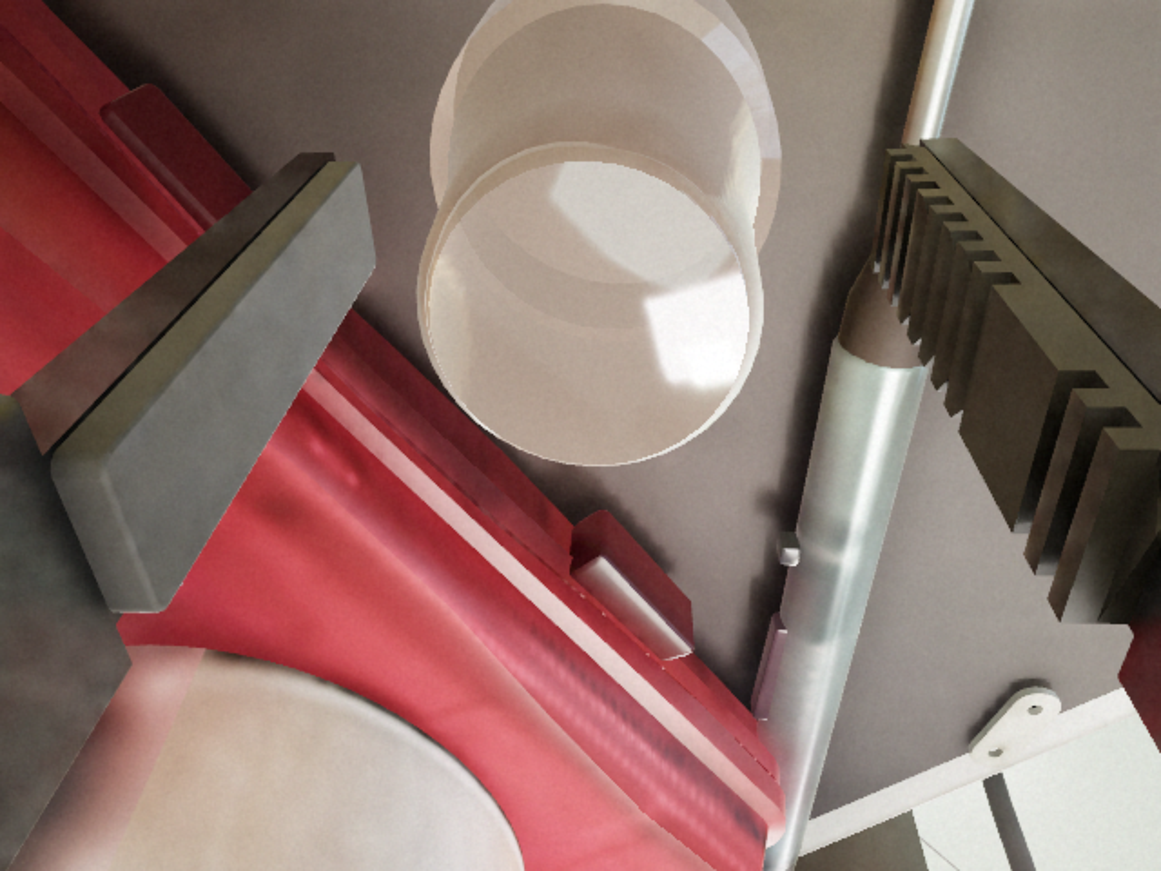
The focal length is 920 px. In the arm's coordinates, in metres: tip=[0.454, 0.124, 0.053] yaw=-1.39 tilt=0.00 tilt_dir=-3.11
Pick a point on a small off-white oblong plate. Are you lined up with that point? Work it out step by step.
Small off-white oblong plate: pixel (1011, 726)
Where the gripper would land: (626, 105)
Error right in the image ≈ 0.082 m
Error up in the image ≈ -0.130 m
Image right, in the arm's axes = (cos(yaw), sin(yaw)) = (cos(-1.39), sin(-1.39)) = (0.180, -0.984)
Image up, in the arm's axes = (-sin(yaw), cos(yaw)) = (0.984, 0.180)
Move = error right × image right + error up × image up = 0.082 × (0.180, -0.984) + (-0.130) × (0.984, 0.180) = (-0.113, -0.104) m
New position = tip + move = (0.454, 0.124) + (-0.113, -0.104) = (0.341, 0.020) m
Length of the move = √((-0.113)² + (-0.104)²) = 0.154 m
Lined up (within 0.02 m)? 0.154 ≥ 0.02, so no
